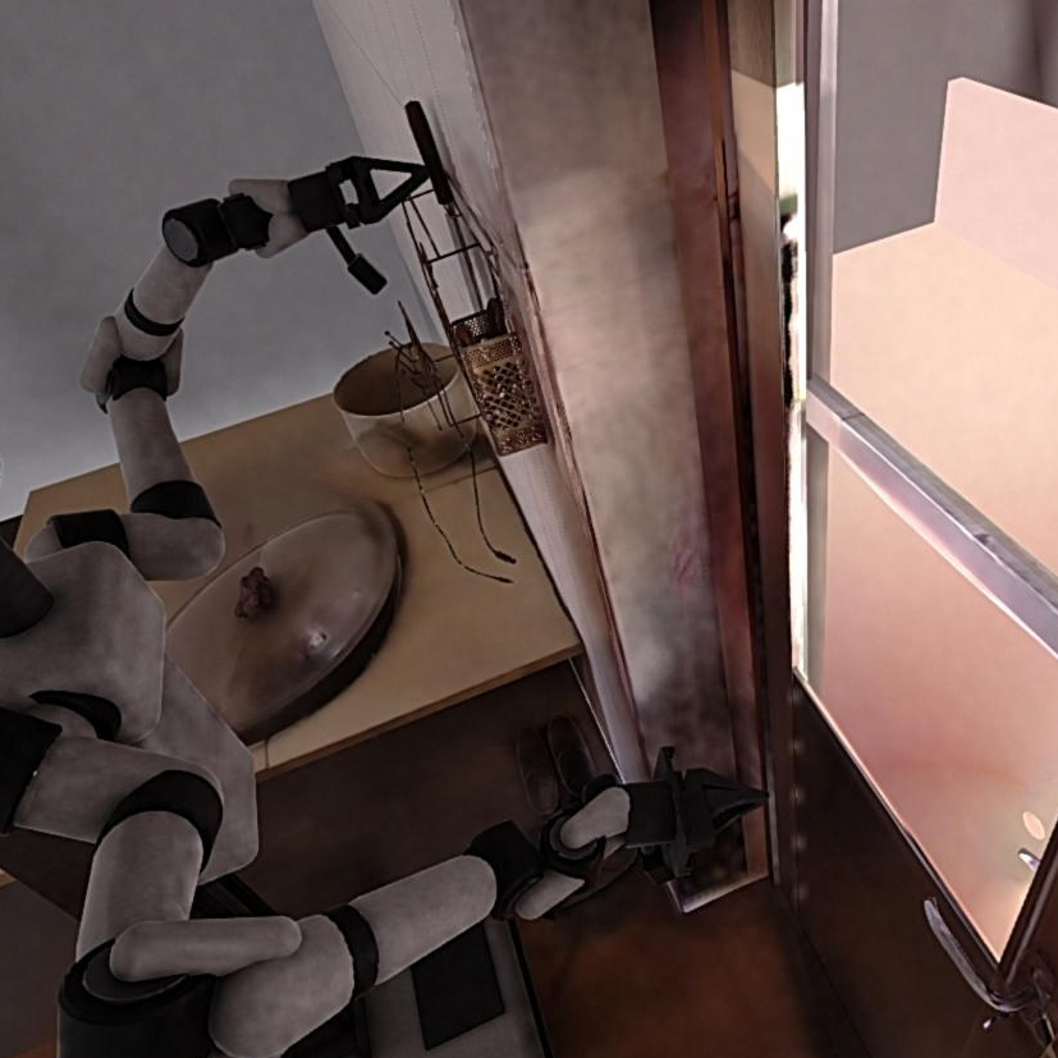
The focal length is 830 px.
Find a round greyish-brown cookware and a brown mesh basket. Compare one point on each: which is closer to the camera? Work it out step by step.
Round greyish-brown cookware: pixel (324, 686), depth ~ 157.5 cm
Brown mesh basket: pixel (503, 434), depth ~ 91.7 cm
Compare the depths: 91.7 < 157.5
Closer: brown mesh basket
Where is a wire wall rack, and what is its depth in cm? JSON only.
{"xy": [426, 363], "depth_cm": 93.9}
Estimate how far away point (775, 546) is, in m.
1.013
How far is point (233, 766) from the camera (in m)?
1.029
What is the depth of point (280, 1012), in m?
0.529
